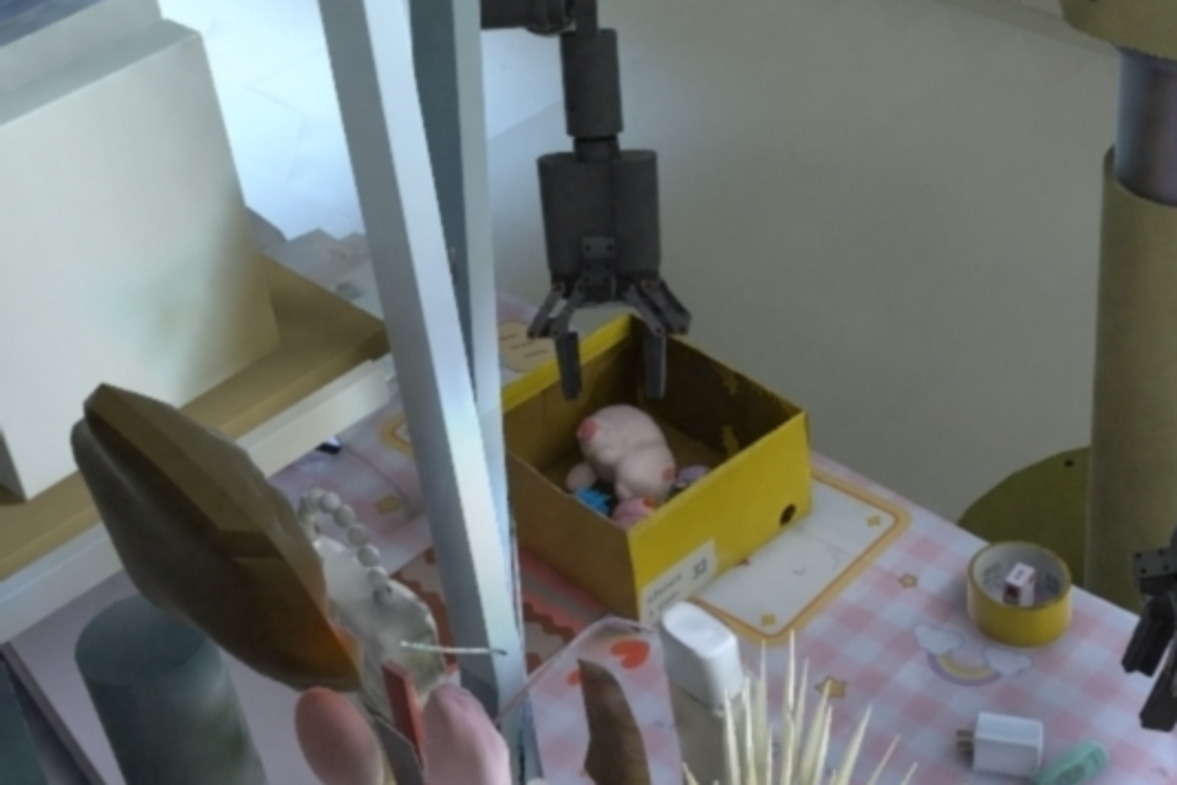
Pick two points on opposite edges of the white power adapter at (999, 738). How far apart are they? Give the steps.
Physical span ≈ 4.6 cm
Opposite edges: (995, 771), (1003, 714)
Span in pixels = √((1003 - 995)² + (771 - 714)²) = 58 px
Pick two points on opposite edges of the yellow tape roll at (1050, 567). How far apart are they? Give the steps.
Physical span ≈ 9.4 cm
Opposite edges: (1019, 540), (1019, 647)
Span in pixels = 647 - 540 = 107 px
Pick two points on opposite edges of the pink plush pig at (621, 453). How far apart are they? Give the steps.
Physical span ≈ 8.9 cm
Opposite edges: (580, 445), (674, 463)
Span in pixels = √((674 - 580)² + (463 - 445)²) = 96 px
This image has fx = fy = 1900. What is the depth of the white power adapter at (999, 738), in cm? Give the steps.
Distance = focal length × physical span / span in pixels = 1900 × 4.6 / 58 = 150.7 cm
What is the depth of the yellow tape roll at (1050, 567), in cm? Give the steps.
Distance = focal length × physical span / span in pixels = 1900 × 9.4 / 107 = 166.9 cm
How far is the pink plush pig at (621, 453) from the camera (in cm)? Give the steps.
Distance = focal length × physical span / span in pixels = 1900 × 8.9 / 96 = 176.1 cm
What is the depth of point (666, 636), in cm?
100.1
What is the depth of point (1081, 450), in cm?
234.1
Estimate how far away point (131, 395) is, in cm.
65.4
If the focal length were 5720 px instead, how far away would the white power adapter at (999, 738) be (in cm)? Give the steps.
Distance = focal length × physical span / span in pixels = 5720 × 4.6 / 58 = 453.7 cm
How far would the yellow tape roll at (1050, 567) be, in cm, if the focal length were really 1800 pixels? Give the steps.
Distance = focal length × physical span / span in pixels = 1800 × 9.4 / 107 = 158.1 cm
